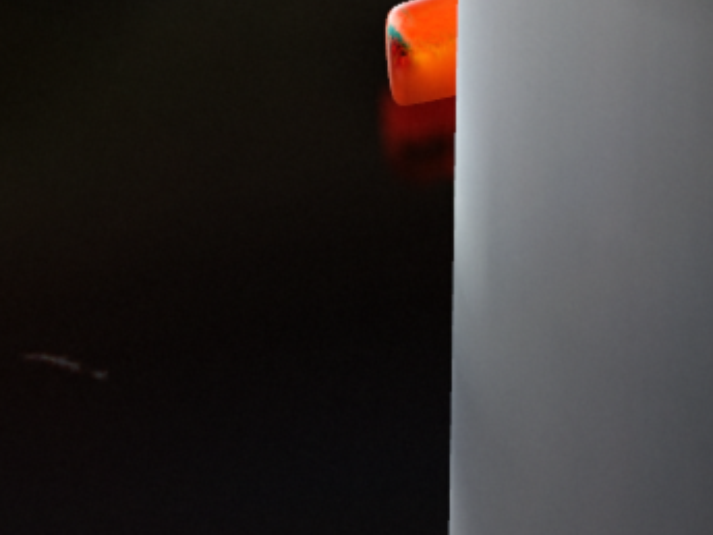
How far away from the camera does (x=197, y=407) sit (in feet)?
2.18

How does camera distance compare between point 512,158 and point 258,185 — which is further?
point 258,185

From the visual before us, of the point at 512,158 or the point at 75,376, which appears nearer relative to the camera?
the point at 512,158

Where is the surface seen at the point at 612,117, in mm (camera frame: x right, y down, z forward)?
(22, -13, 470)

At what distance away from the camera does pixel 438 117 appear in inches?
27.88

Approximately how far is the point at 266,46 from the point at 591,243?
9.54 inches

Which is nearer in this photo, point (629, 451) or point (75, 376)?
point (629, 451)

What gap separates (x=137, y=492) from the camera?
652 mm

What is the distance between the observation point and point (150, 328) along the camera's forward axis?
67.5 centimetres

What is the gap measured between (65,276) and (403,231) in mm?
43

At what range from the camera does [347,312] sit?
67.8cm

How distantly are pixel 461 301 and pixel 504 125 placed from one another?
3.1 cm

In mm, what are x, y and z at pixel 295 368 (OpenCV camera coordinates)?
(-8, 12, 670)

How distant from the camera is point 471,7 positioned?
1.593 feet

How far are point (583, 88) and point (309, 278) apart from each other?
21.5cm

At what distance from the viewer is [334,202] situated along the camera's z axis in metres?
0.69

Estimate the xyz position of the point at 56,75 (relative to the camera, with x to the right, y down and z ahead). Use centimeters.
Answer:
(-3.9, -2.5, 71.4)

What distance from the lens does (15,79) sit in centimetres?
71.3

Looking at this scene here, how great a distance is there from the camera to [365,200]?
69.5 cm

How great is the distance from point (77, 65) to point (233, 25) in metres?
0.02

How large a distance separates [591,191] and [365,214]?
0.711 ft
